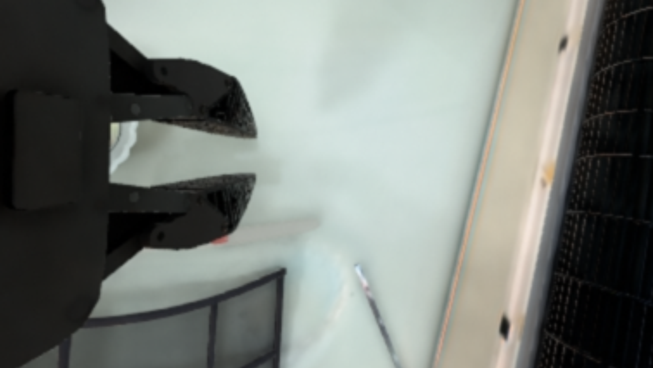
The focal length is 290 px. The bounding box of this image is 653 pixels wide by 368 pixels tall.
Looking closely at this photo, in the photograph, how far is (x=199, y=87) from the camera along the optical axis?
0.409ft

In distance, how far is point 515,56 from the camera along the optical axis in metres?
0.28

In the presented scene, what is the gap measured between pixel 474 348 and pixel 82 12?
1.031 feet

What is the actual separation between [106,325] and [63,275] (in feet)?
0.49

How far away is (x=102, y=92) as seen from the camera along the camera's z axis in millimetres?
71

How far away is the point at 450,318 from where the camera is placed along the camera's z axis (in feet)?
0.93

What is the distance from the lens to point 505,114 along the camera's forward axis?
0.908 feet

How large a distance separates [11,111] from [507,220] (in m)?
0.29

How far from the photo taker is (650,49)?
22.5cm

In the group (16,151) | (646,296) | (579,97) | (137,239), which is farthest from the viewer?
(579,97)

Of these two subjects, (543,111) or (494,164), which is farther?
(494,164)

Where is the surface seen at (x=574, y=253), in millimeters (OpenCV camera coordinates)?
(224, 60, 247)

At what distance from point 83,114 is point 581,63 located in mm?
403

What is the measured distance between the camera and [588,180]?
247 millimetres

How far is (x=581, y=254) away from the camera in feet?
0.79

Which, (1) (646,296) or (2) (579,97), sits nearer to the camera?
(1) (646,296)

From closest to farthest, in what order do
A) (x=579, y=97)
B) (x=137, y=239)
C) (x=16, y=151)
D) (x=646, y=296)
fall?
(x=16, y=151) < (x=137, y=239) < (x=646, y=296) < (x=579, y=97)

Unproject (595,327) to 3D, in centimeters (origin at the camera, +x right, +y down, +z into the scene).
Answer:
(21.5, 11.1, 22.2)

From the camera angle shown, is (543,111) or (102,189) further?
(543,111)

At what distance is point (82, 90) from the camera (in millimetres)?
66

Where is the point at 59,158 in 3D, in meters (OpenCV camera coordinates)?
(-0.050, -0.006, 0.061)

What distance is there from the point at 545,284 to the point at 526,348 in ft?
0.20

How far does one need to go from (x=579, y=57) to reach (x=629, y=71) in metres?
0.05
